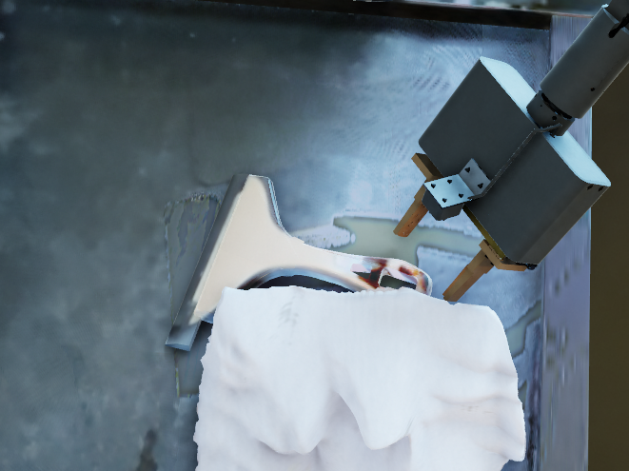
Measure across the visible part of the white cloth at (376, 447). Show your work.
Real size ≈ 24.2 cm
Edges: (198, 446), (526, 449)
Size in pixels = √((526 - 198)² + (449 - 446)²) = 328 px
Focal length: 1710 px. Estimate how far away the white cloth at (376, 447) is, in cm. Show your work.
Distance from the camera = focal length · real size / size in pixels = 1710 · 24.2 / 328 = 126.2 cm
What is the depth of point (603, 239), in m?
1.822
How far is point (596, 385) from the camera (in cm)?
207.2
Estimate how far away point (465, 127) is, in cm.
133.2
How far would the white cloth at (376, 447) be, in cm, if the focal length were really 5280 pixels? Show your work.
Distance from the camera = focal length · real size / size in pixels = 5280 · 24.2 / 328 = 389.6 cm
